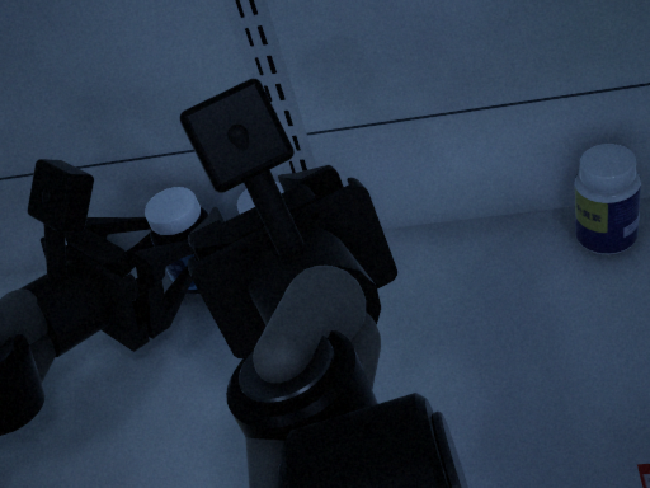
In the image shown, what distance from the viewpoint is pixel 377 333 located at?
408 mm

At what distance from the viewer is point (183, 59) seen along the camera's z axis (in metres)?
0.623

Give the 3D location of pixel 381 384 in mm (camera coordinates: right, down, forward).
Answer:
(42, 103, 622)

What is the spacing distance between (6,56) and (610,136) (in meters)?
0.461

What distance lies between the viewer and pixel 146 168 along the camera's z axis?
70.2 centimetres

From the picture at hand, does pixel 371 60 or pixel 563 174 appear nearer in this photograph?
pixel 371 60

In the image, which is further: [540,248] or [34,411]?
[540,248]

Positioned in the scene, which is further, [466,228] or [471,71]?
[466,228]

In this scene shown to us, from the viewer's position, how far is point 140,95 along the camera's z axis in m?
0.649

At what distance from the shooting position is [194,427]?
2.068ft

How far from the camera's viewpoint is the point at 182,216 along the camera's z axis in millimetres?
661

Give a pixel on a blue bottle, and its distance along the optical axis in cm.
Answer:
[598, 215], 63.3 cm

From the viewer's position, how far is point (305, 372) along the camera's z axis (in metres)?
0.343

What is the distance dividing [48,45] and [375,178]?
0.890ft

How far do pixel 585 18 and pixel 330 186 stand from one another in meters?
0.243

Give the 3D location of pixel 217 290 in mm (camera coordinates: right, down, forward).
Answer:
(-56, 24, 440)

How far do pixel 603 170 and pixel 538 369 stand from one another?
15.1 centimetres

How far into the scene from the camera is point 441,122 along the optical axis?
0.652 m
